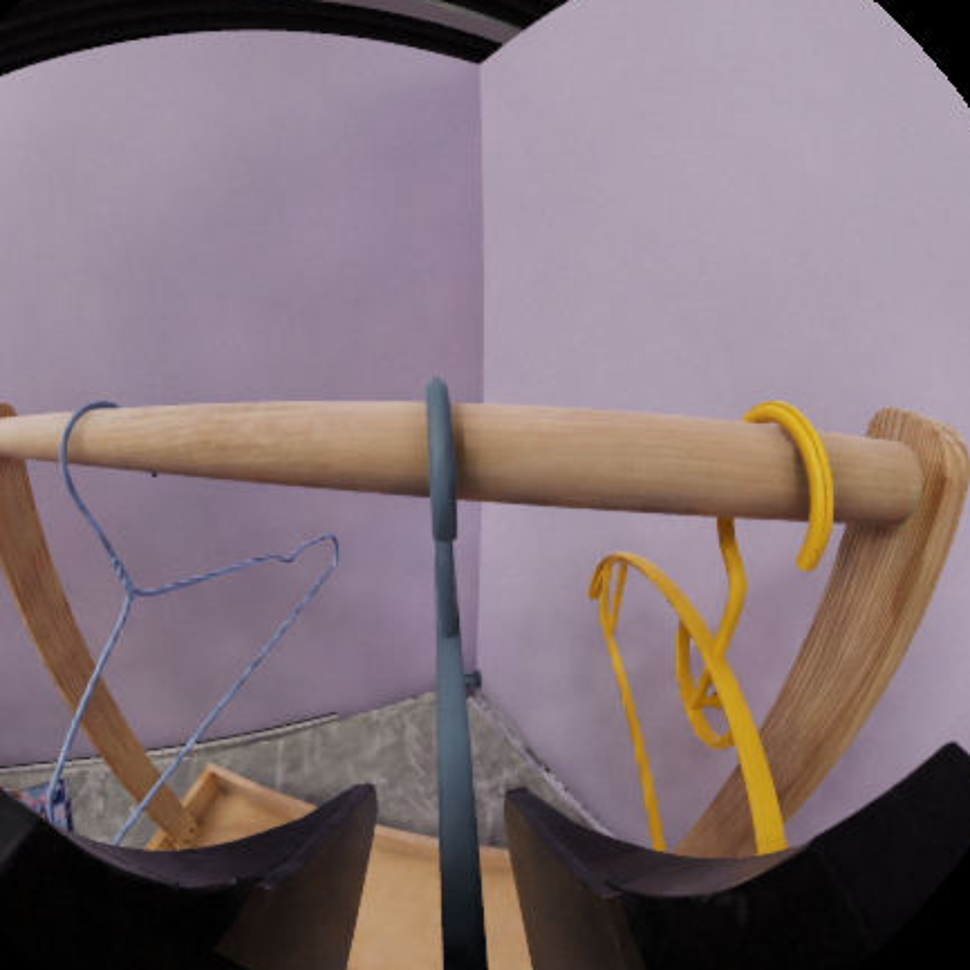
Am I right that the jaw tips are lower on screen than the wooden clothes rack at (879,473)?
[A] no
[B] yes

B

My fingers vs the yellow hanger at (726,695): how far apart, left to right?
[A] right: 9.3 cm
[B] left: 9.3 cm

A

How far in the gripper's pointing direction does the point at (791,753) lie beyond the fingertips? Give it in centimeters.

1.1 cm

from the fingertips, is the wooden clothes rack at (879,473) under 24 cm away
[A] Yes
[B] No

A

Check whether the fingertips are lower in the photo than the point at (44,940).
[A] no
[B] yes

A

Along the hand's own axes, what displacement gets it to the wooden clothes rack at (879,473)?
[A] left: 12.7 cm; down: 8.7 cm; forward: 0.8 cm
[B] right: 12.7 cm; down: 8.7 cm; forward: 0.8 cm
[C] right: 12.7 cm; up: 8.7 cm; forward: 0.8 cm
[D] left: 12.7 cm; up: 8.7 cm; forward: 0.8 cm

C

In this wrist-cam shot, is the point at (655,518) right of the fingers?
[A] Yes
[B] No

A

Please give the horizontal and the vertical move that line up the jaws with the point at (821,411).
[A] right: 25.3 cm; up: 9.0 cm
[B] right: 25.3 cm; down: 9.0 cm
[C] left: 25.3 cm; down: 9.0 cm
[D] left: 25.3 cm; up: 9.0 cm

A

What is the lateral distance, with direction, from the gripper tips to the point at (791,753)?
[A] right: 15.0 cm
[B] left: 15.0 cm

A

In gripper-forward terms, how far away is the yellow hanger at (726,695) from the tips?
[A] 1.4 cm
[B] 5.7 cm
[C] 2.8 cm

A

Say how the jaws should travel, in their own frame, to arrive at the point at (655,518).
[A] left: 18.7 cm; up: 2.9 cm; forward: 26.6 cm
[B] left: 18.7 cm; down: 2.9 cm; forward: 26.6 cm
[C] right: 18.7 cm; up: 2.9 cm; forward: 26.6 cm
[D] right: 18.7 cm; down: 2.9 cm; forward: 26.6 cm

D

